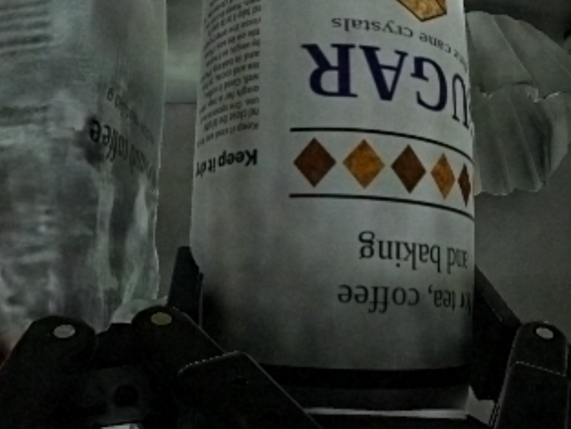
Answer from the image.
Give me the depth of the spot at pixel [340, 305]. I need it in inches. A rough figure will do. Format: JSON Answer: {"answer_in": 5}
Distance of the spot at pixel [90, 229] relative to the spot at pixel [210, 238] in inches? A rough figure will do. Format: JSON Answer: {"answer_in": 2}
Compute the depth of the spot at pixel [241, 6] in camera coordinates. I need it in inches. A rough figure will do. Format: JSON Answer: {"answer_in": 6}
